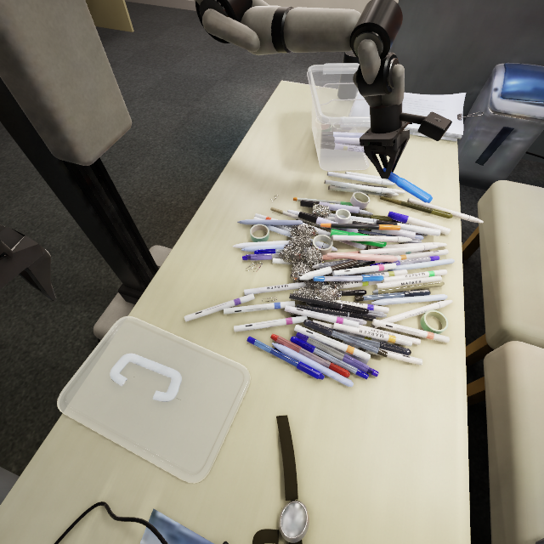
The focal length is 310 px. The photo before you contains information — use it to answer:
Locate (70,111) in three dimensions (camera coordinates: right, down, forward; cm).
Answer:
(-35.1, -27.9, 53.2)

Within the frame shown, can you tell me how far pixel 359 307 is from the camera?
56.4cm

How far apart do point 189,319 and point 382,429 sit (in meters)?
0.37

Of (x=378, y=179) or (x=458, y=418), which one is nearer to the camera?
(x=458, y=418)

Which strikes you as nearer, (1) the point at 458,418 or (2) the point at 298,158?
(1) the point at 458,418

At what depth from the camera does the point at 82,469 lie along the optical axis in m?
0.44

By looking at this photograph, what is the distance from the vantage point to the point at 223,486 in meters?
0.43

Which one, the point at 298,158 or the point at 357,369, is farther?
the point at 298,158

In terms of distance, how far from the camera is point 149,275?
1127 millimetres

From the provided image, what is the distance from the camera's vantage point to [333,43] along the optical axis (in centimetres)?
49.3

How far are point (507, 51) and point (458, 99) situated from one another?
3.946 ft

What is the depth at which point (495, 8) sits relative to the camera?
5.170ft

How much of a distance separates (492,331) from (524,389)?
22.1cm

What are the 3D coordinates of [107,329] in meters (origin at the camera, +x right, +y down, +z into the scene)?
(-0.627, 0.219, 1.165)

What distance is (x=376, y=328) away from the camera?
567 millimetres

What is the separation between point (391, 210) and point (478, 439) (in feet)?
3.26

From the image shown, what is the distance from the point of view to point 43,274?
26.5 cm

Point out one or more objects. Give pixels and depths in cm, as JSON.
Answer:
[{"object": "translucent box lid", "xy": [110, 400], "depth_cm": 49.0}, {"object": "wristwatch", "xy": [288, 520], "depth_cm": 40.1}, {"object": "pale blue pen", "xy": [294, 223], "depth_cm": 67.2}, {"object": "ballpoint pen", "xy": [356, 371], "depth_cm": 51.3}, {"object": "green tape roll", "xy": [435, 314], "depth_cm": 57.3}]
